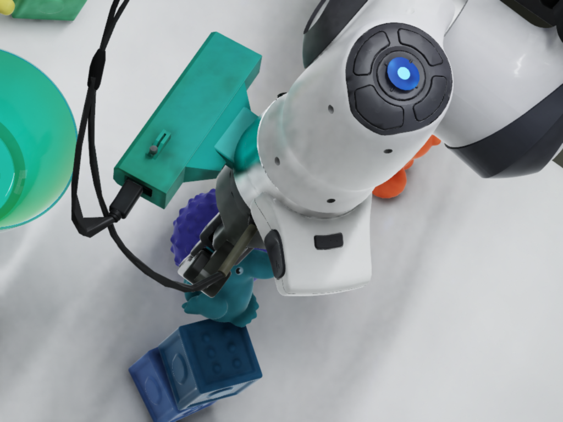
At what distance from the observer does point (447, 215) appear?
5.982ft

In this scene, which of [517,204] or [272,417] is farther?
[517,204]

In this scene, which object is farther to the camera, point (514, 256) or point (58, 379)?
point (514, 256)

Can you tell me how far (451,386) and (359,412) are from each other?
9.0 cm

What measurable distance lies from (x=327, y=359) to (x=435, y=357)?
100 millimetres

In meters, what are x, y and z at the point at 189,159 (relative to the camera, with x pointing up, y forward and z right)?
(0.034, 1.384, -0.060)

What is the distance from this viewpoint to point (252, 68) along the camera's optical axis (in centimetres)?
142.4

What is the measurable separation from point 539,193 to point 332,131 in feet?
2.05

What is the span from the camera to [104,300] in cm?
167.6

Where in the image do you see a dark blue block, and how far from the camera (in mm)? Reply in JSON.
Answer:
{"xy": [217, 371], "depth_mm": 1574}

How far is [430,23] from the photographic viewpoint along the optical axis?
129.7 centimetres

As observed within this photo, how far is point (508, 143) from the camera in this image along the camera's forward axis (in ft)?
4.41

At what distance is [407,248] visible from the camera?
5.896 ft

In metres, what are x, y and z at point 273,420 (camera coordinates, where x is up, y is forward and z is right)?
(-0.170, 1.697, -0.006)

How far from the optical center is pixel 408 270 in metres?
1.79

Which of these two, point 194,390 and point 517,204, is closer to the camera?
point 194,390

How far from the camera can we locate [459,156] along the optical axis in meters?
1.38

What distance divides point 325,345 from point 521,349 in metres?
0.18
